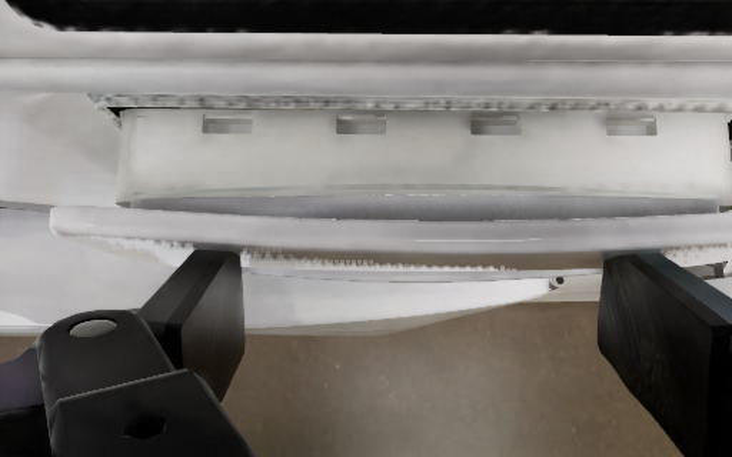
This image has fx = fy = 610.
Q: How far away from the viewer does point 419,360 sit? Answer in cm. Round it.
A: 94 centimeters
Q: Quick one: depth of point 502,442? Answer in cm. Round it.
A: 92 centimeters
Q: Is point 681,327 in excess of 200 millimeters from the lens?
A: No
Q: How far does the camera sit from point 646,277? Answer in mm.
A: 96 millimeters
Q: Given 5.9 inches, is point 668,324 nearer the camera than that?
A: Yes
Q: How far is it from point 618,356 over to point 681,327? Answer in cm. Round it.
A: 2 centimeters
